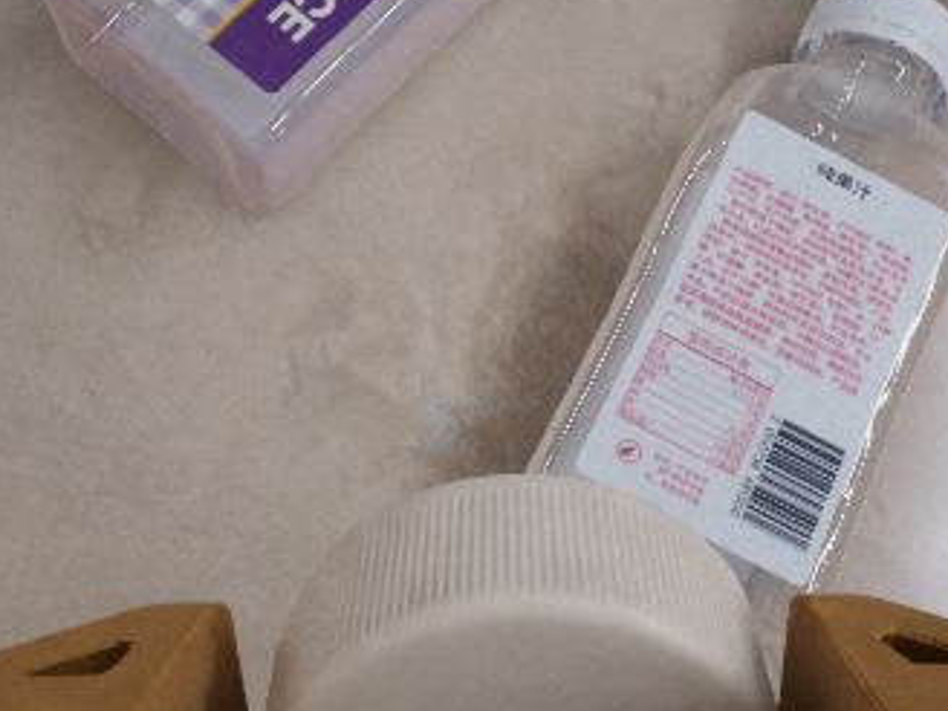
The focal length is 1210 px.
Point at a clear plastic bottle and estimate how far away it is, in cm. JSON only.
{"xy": [755, 325], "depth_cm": 25.5}
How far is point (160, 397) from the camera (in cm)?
27.2
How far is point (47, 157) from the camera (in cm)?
28.1
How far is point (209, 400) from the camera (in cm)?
27.3
